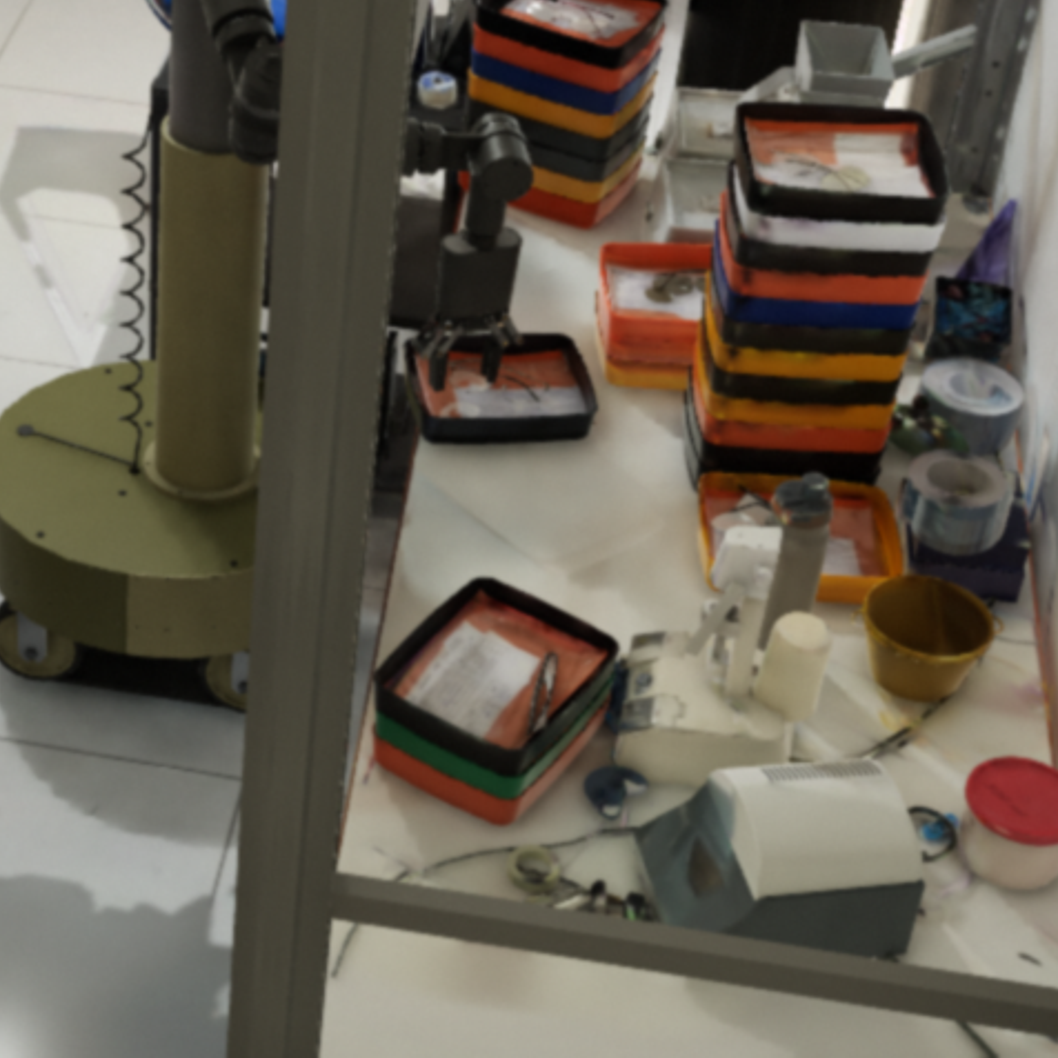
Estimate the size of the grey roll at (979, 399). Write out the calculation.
Real size: about 13.9 cm
Endpoints: (939, 357), (1013, 435)
Apparent size = sqrt((1013 - 939)^2 + (435 - 357)^2) = 108 px
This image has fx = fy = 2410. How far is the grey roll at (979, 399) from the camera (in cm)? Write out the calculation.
Distance from the camera = focal length * real size / apparent size = 2410 * 13.9 / 108 = 310.2 cm
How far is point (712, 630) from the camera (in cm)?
245.0
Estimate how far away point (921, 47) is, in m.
3.424
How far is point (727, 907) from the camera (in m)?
2.297
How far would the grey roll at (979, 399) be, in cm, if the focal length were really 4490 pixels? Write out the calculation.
Distance from the camera = focal length * real size / apparent size = 4490 * 13.9 / 108 = 577.9 cm
